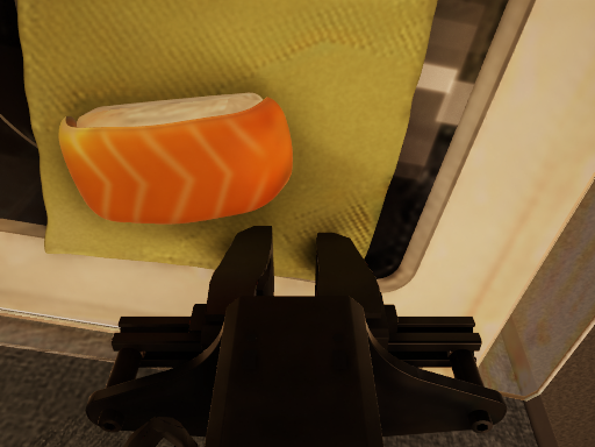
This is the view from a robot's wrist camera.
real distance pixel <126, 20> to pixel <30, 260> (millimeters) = 107
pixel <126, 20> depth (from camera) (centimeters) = 13.2
